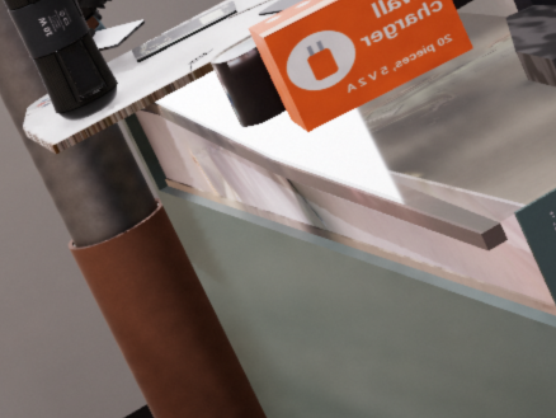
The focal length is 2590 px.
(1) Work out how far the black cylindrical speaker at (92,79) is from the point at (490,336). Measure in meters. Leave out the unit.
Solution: 0.9
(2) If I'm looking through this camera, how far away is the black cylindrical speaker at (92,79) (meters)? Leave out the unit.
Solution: 3.2
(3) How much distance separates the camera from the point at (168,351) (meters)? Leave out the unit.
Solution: 3.8
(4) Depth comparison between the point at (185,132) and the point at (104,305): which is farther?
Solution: point at (104,305)
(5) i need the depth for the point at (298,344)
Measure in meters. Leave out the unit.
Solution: 3.1
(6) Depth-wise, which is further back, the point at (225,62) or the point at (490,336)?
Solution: point at (225,62)
